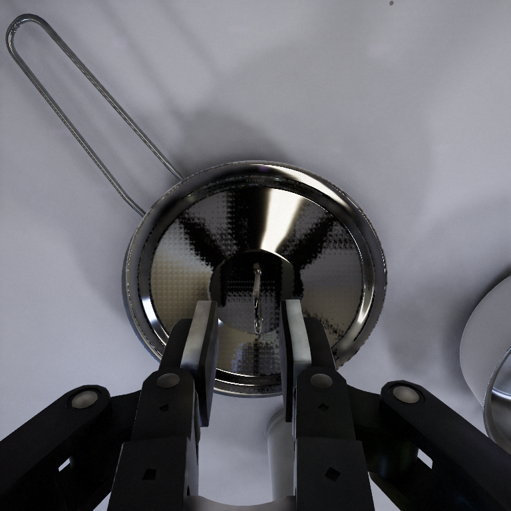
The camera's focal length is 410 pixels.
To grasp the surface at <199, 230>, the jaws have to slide left.
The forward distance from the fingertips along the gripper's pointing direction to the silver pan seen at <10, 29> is 1.8cm.
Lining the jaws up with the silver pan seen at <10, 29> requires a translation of 7.2cm to the left and 9.2cm up.
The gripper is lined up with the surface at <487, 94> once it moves 8.9cm to the right and 7.3cm up.
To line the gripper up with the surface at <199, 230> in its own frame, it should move 1.8cm to the left and 2.9cm up.
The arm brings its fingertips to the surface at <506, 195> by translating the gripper 10.5cm to the right, 3.5cm up and 4.0cm forward.
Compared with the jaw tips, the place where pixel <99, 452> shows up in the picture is lower.
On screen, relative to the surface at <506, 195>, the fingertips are lower.
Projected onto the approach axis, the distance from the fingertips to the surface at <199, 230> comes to 1.5cm.
